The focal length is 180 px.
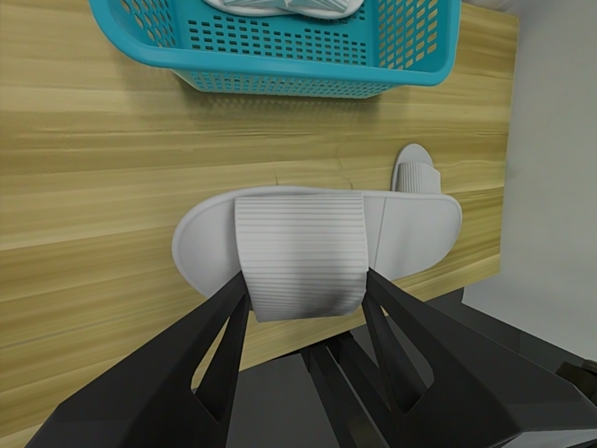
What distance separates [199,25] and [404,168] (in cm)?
35.5

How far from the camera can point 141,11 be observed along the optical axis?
0.16 m

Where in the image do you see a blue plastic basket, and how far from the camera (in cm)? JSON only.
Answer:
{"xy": [130, 38], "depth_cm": 13.5}

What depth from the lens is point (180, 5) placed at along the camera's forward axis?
0.22 m

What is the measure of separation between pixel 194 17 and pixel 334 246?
1.067 feet

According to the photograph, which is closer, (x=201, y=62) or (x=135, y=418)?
(x=135, y=418)

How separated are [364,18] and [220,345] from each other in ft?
1.44

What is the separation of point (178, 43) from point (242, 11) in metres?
0.09

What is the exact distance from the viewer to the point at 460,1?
0.21 m

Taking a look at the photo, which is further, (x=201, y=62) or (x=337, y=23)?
(x=337, y=23)

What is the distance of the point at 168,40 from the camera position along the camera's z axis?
19.8cm

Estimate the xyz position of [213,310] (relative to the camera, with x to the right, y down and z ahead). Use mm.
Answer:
(-31, 32, 68)

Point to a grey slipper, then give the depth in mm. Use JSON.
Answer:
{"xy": [283, 252], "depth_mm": 91}

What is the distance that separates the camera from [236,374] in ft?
0.28

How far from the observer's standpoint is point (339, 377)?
0.43 m

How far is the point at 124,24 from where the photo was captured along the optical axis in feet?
0.46

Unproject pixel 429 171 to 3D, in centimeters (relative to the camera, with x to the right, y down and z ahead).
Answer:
(22.6, -8.9, 31.7)

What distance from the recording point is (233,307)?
83 millimetres

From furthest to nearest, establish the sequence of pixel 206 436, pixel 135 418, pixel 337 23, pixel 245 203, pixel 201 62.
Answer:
pixel 337 23 > pixel 201 62 > pixel 245 203 > pixel 206 436 > pixel 135 418
